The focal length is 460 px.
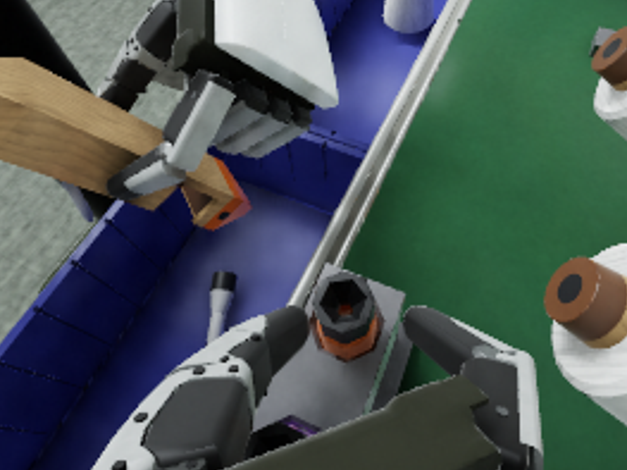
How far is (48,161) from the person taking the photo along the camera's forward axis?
239 mm

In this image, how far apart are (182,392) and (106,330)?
39.5cm

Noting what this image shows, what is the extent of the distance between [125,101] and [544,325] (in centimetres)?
29.7

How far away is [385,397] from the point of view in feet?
0.912

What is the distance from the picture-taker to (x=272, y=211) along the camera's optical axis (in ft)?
1.830

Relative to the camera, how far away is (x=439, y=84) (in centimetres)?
37.9

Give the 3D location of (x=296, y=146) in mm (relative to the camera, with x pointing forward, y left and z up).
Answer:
(464, 10, 98)

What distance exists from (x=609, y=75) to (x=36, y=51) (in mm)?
595

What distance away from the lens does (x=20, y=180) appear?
1.593 metres

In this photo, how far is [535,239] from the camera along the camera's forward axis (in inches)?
12.29

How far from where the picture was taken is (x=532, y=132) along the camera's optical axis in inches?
13.69

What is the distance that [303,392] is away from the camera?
21.1cm

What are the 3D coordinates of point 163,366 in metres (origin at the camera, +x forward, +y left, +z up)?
(0.501, 0.140, -0.118)
